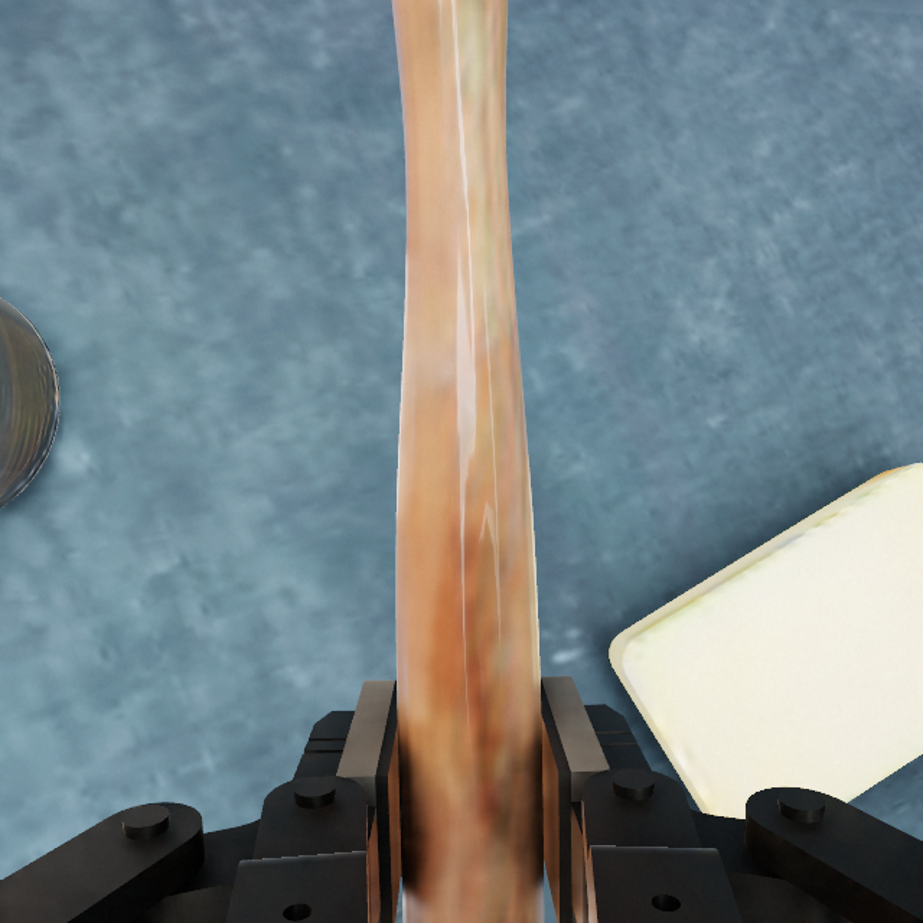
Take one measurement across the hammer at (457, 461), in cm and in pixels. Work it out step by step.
True size ≈ 1.8 cm
Edge pixels: (398, 462), (529, 460)
Size in the image = √((529 − 398)² + (462 − 460)²) = 131 px
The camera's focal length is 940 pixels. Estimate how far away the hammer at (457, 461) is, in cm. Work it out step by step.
Distance from the camera = focal length × true size ÷ size in the image = 940 × 1.8 ÷ 131 = 12.9 cm
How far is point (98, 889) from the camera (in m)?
0.094
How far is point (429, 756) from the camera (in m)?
0.127
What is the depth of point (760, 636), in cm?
27.1
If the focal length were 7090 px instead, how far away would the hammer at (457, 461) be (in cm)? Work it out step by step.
Distance from the camera = focal length × true size ÷ size in the image = 7090 × 1.8 ÷ 131 = 97.4 cm
